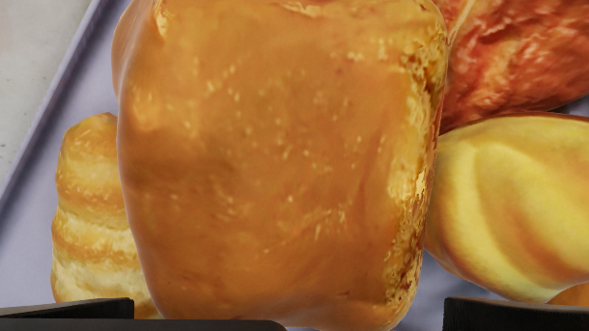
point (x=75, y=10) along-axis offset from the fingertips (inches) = 2.0
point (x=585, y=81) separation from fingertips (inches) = 4.7
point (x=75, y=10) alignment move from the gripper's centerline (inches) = left by 3.2 and up by 3.9
